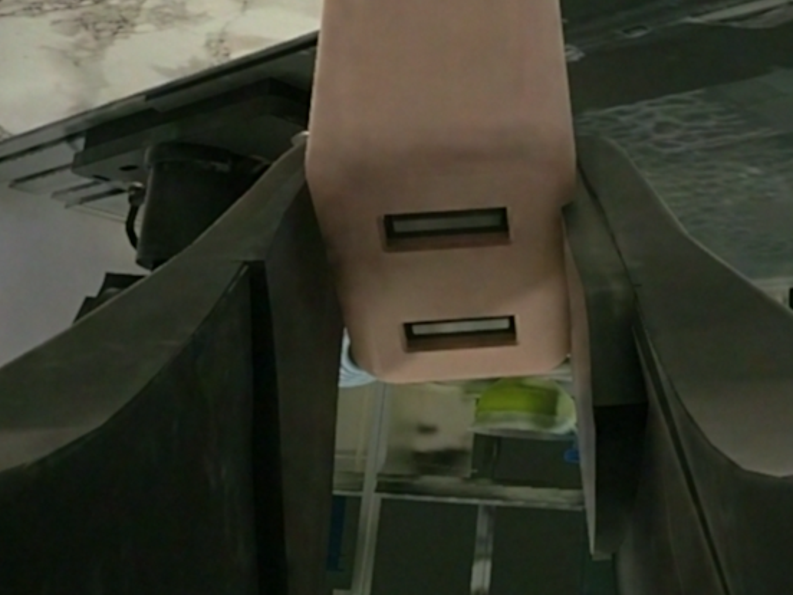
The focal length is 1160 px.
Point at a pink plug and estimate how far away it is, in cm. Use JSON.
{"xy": [453, 256], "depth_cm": 12.0}
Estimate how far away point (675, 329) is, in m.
0.086
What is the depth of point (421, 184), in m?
0.112
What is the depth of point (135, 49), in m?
0.533
